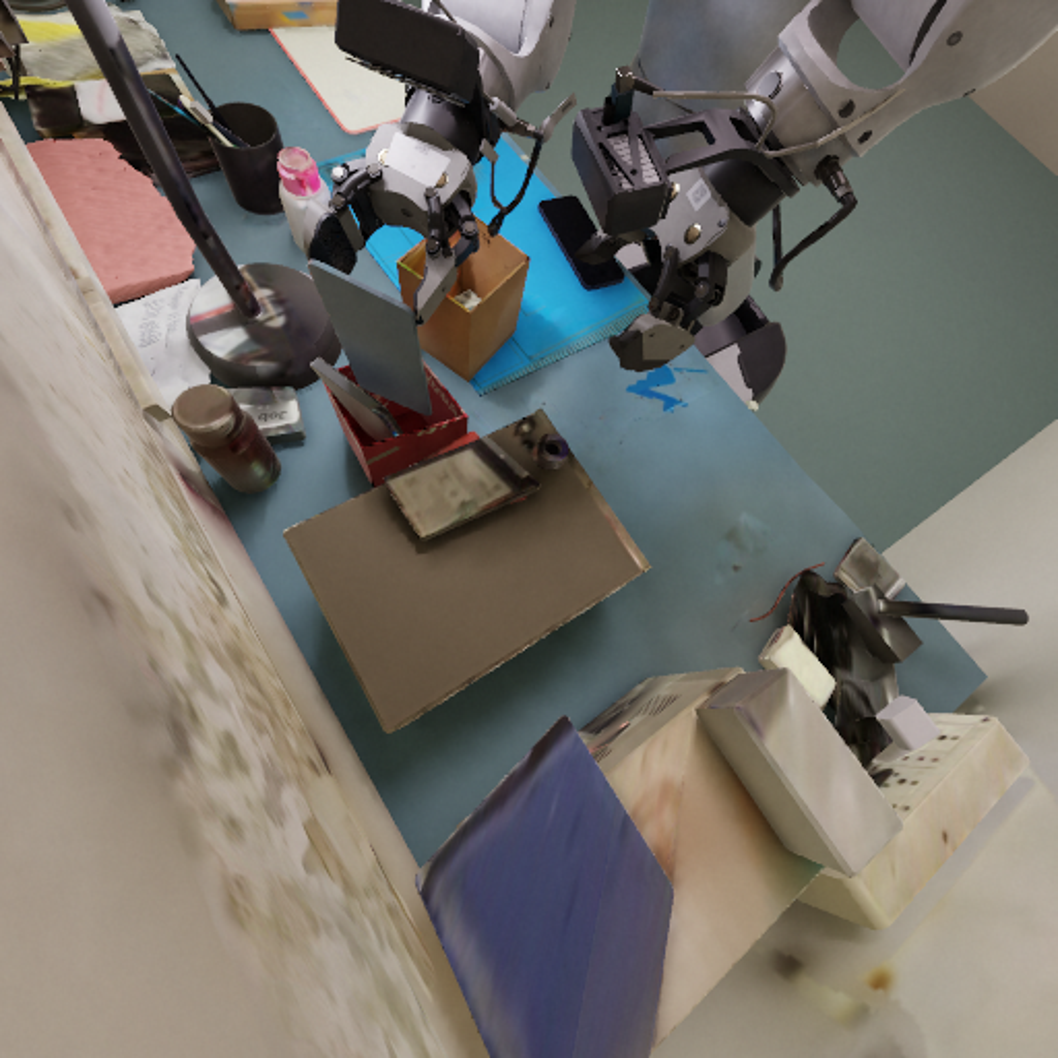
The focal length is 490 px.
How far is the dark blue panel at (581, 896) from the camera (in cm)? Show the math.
Actual span ≈ 13.8 cm
Endpoints: (446, 955), (659, 863)
Span in pixels = √((659 - 446)² + (955 - 863)²) = 232 px
Depth = focal length × actual span / span in pixels = 490 × 13.8 / 232 = 29.1 cm
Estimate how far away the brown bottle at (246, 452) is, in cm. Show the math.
Actual span ≈ 5.7 cm
Endpoints: (217, 472), (266, 439)
Span in pixels = √((266 - 217)² + (472 - 439)²) = 59 px
Depth = focal length × actual span / span in pixels = 490 × 5.7 / 59 = 47.3 cm
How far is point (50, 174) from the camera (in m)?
0.621
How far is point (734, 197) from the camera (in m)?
0.311
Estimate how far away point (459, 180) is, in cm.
34.5
